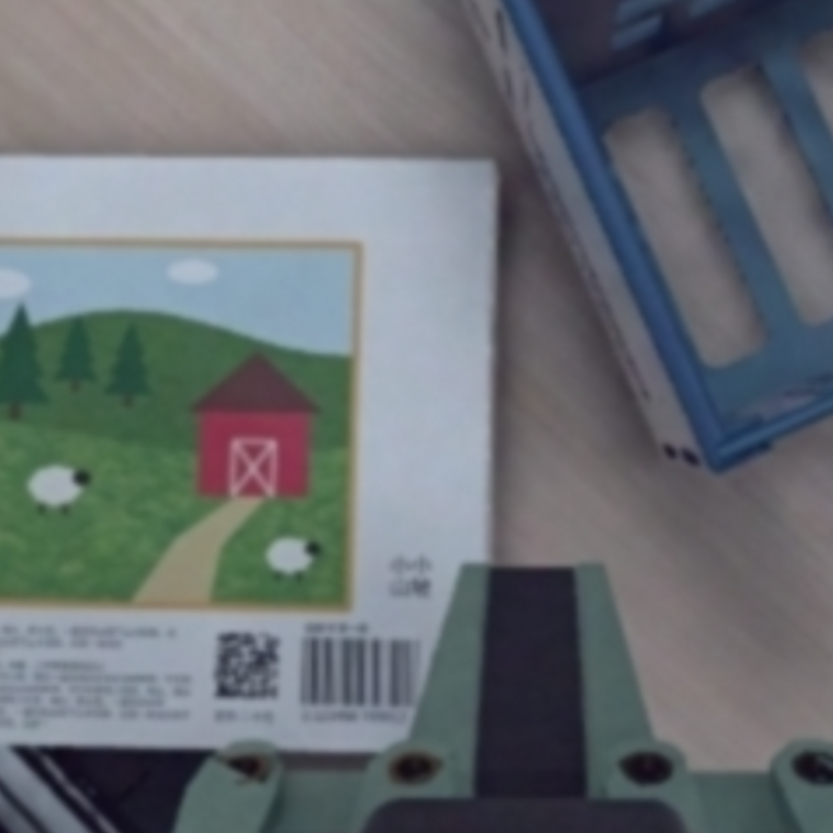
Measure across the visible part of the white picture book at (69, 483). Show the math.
Real size ≈ 12.5 cm
Opposite edges: (64, 744), (76, 157)
Size in pixels = √((76 - 64)² + (744 - 157)²) = 587 px
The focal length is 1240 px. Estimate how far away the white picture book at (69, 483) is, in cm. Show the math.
Distance = focal length · real size / size in pixels = 1240 · 12.5 / 587 = 26.4 cm
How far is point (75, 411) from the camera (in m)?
0.266
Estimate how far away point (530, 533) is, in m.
0.276
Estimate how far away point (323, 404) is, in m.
0.265
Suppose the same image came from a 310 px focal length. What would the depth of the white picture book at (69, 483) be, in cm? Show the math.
Distance = focal length · real size / size in pixels = 310 · 12.5 / 587 = 6.6 cm
